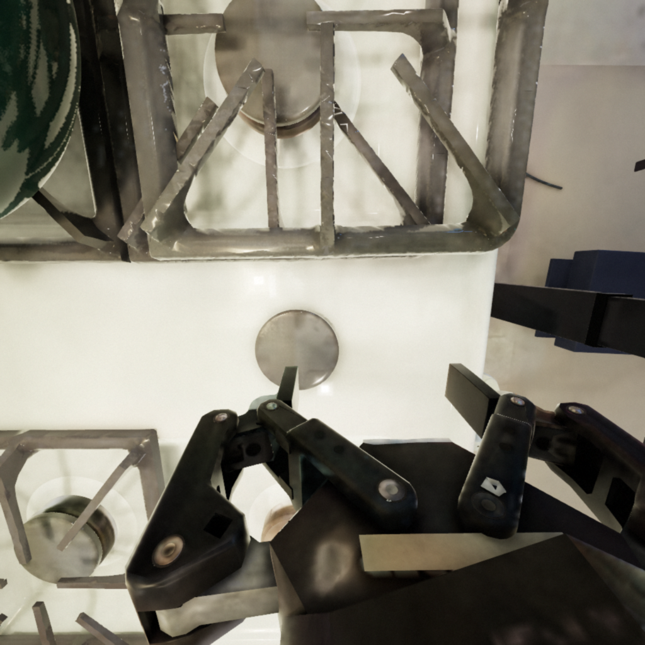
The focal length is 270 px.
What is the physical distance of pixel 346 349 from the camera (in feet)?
0.734

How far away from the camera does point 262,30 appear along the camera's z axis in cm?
17.8

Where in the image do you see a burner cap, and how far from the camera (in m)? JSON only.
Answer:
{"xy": [276, 348], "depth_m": 0.215}

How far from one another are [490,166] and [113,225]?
25.4 centimetres

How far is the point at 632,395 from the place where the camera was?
4.092 ft

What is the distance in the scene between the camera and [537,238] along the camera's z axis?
1096 millimetres

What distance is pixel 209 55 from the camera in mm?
205

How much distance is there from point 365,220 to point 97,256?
0.203 metres

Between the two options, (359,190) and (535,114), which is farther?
(535,114)

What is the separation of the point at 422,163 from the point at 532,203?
120.7cm

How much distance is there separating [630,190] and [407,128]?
147.5 cm

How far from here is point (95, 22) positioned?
0.557 feet

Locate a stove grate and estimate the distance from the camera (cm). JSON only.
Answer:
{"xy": [145, 30], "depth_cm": 14.8}

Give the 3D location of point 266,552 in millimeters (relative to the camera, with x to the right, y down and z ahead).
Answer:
(-14, 56, 67)

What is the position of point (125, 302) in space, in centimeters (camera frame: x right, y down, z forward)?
(-15.5, -1.6, 21.6)

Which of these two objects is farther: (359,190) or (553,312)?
(553,312)

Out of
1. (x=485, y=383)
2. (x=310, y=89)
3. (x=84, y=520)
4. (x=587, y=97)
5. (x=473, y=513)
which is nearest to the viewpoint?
(x=473, y=513)

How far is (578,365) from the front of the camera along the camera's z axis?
121.1cm

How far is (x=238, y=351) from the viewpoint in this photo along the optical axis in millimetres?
224
